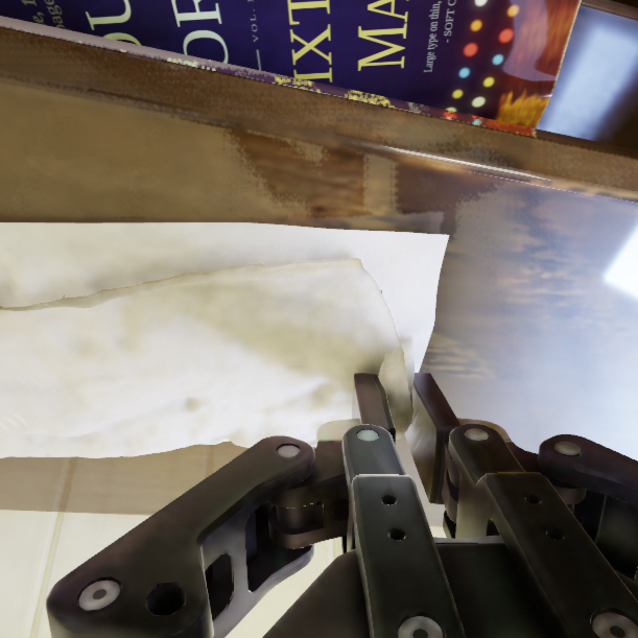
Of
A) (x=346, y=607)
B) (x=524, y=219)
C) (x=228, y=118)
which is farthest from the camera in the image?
(x=524, y=219)

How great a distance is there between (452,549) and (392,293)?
68 millimetres

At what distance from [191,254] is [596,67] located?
0.629ft

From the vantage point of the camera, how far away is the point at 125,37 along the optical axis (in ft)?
0.605

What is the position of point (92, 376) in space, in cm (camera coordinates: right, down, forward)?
(-6.7, 1.7, 16.4)

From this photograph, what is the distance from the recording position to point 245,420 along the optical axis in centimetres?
19.2

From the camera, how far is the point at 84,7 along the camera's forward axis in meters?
0.177

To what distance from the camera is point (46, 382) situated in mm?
170

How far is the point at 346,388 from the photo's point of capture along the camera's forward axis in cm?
17.5

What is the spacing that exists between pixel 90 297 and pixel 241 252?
39mm

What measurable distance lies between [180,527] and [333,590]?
2.9 centimetres

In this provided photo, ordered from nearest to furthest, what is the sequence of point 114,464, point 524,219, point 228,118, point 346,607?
point 346,607 < point 228,118 < point 524,219 < point 114,464

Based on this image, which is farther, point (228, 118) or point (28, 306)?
point (28, 306)

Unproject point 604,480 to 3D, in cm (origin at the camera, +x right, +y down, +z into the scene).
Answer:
(5.7, 3.3, 11.2)

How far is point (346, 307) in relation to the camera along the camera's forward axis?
141mm

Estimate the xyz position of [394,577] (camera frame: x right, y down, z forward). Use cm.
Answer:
(1.1, 3.7, 7.8)

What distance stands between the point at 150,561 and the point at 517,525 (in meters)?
0.059

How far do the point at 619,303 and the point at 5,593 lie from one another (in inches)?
12.83

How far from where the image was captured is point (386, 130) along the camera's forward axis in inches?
4.39

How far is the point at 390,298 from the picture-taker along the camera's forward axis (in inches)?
5.68

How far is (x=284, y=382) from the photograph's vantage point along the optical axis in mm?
176

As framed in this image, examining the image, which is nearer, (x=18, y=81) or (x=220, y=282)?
(x=18, y=81)

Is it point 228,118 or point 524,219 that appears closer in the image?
point 228,118
